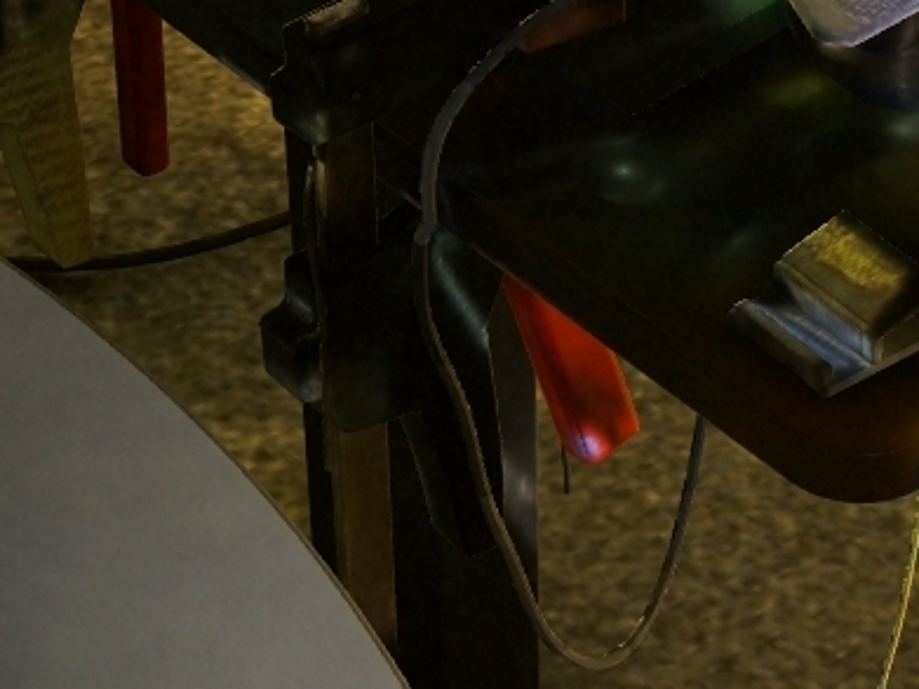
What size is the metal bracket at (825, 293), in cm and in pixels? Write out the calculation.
Real span ≈ 4.5 cm
Opposite edges: (782, 259), (905, 357)
Span in the image = √((905 − 782)² + (357 − 259)²) = 157 px
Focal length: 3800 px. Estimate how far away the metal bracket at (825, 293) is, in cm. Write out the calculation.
Depth = focal length × real span ÷ span in the image = 3800 × 4.5 ÷ 157 = 108.9 cm
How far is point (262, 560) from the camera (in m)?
1.095
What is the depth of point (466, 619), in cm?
140.2
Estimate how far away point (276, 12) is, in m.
1.164
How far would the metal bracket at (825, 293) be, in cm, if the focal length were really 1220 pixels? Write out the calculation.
Depth = focal length × real span ÷ span in the image = 1220 × 4.5 ÷ 157 = 35.0 cm
